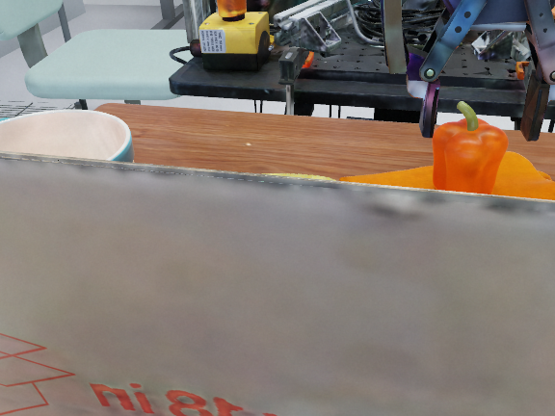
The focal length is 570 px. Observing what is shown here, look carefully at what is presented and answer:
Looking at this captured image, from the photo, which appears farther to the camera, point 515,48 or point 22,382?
point 515,48

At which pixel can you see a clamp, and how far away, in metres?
(288, 70), 0.623 metres

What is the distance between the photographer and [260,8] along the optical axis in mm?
856

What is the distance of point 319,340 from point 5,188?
0.124m

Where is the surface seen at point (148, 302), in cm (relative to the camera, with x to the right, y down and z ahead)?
(-5.0, 3.7, 22.5)

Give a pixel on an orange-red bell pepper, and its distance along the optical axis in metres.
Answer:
(475, 147), 0.372 metres

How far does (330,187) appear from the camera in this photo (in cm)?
16.0

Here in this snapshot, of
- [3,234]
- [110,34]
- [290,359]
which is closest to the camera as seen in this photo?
[3,234]

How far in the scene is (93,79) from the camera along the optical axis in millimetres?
1492

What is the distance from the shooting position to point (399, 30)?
327 millimetres

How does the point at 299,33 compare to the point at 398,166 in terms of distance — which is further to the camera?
the point at 299,33

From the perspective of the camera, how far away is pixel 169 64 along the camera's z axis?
1561 millimetres

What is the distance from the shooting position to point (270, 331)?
221 millimetres

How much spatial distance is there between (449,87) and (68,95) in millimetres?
1156

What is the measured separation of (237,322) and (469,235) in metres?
0.099

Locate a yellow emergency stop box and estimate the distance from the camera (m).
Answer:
(248,49), 0.701 m

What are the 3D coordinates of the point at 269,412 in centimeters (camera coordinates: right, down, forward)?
(-0.4, 9.7, 27.0)

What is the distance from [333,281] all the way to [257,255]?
0.089ft

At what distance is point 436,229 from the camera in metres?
0.163

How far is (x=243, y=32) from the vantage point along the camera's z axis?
69.1cm
